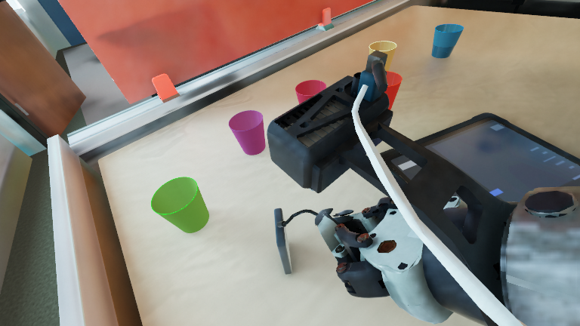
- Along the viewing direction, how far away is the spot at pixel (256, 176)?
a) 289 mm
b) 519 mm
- b
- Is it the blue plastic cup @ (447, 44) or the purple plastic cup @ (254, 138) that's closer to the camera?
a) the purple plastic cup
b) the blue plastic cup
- a
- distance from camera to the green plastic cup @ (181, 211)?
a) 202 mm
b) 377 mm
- b
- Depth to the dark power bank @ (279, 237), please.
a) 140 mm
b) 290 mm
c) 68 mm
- b
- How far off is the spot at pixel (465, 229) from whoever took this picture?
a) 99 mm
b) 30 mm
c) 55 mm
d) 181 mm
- a
